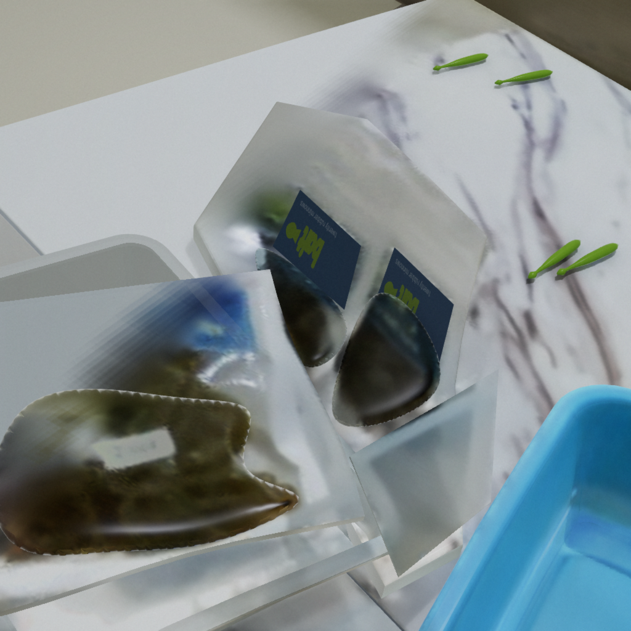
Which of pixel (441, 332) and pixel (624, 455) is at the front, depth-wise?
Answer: Pixel (624, 455) is in front.
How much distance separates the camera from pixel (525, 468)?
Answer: Estimated at 32.9 cm.
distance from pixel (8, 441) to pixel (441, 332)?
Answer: I'd say 18.7 cm.
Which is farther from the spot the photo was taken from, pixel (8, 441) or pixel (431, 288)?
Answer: Pixel (431, 288) is more distant.
